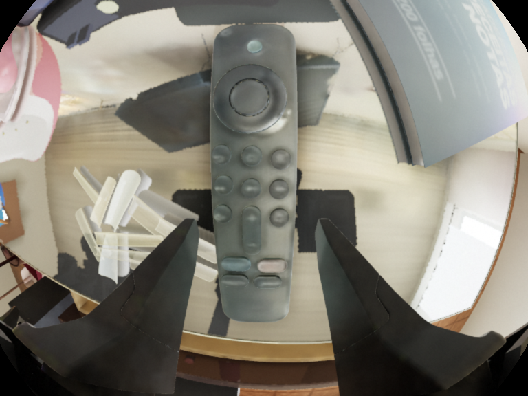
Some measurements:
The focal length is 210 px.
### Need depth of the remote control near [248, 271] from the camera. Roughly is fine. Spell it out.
four inches

